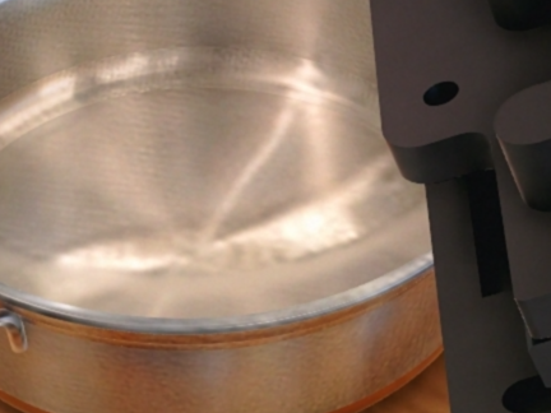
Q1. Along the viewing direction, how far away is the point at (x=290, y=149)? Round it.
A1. about 0.45 metres

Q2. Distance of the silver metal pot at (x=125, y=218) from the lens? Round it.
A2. about 0.43 metres

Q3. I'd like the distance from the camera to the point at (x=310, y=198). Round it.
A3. about 0.44 metres

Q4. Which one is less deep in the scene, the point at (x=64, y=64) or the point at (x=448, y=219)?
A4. the point at (x=448, y=219)

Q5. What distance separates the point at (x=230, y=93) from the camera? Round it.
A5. about 0.46 metres

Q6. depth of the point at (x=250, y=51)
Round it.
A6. about 0.46 metres

